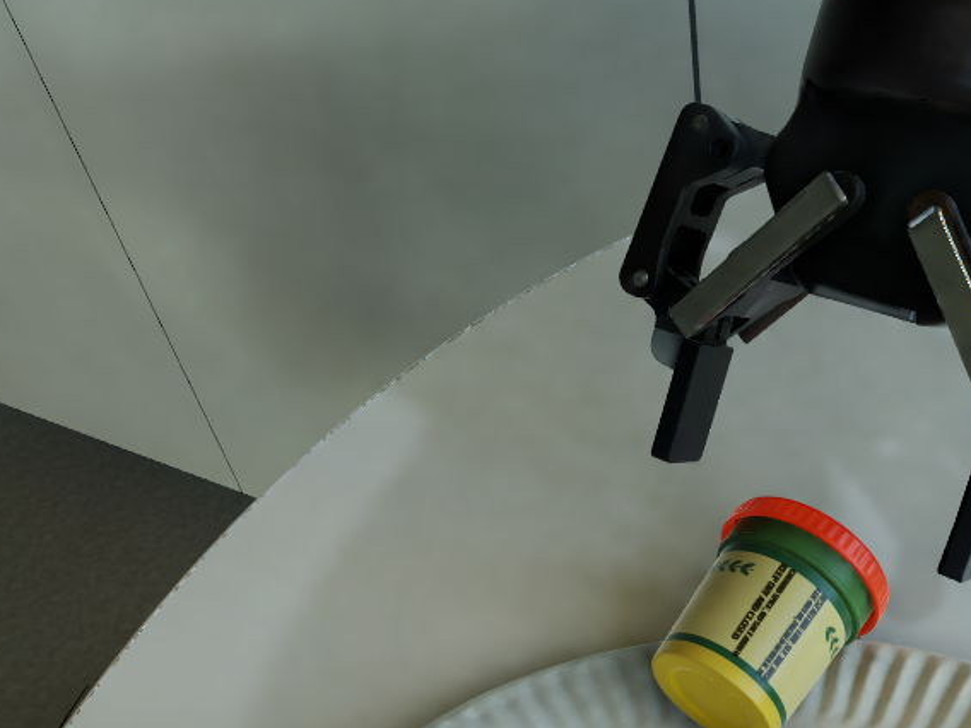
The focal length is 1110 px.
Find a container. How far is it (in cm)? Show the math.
Position in the image: (780, 609)
Endpoints: (690, 717), (825, 542)
Apparent size = √((825 − 690)² + (717 − 542)²) = 221 px
True size ≈ 6.2 cm
Depth = focal length × true size / apparent size = 1110 × 6.2 / 221 = 31.1 cm
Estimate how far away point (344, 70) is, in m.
1.21
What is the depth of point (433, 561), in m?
0.38
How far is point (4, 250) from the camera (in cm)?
189.0
